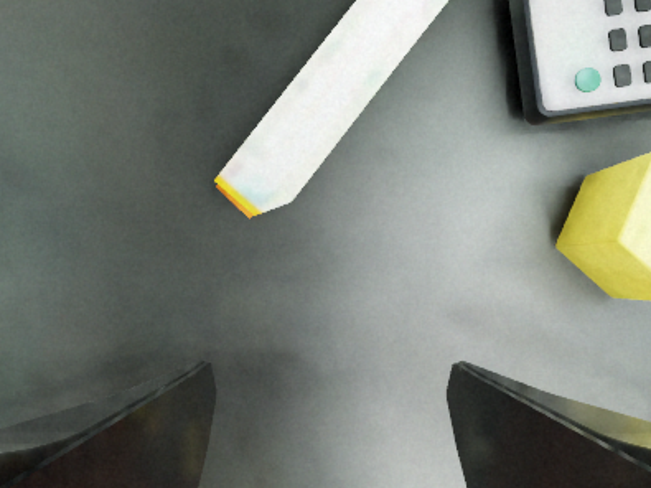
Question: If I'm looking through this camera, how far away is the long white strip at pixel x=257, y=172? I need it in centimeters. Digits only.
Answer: 18.2

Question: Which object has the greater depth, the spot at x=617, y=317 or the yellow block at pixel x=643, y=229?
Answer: spot at x=617, y=317

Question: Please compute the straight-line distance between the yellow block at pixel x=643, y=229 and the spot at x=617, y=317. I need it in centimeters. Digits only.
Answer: 4.9

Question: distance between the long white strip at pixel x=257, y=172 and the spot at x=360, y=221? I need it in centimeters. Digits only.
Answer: 3.6

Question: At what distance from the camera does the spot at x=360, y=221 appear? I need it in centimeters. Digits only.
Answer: 18.7

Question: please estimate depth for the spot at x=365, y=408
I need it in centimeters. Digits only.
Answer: 18.4

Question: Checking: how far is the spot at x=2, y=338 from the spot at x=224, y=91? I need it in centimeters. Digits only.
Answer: 10.8

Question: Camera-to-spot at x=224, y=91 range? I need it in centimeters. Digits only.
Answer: 18.9

